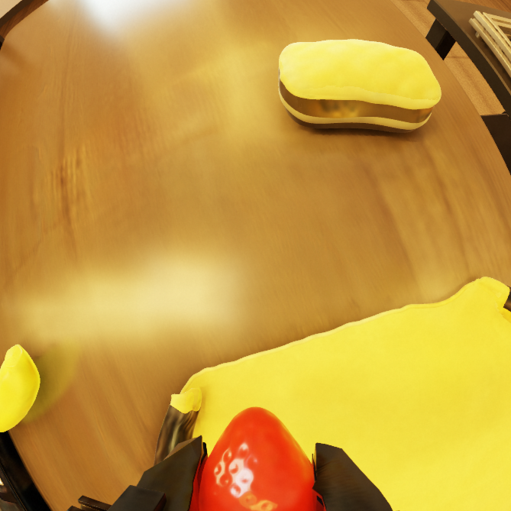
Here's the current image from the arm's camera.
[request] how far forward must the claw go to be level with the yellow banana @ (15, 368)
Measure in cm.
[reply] About 2.1 centimetres.
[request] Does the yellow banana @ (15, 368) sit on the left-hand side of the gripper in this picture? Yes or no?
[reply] yes
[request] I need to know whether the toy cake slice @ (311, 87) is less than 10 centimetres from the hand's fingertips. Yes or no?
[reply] no
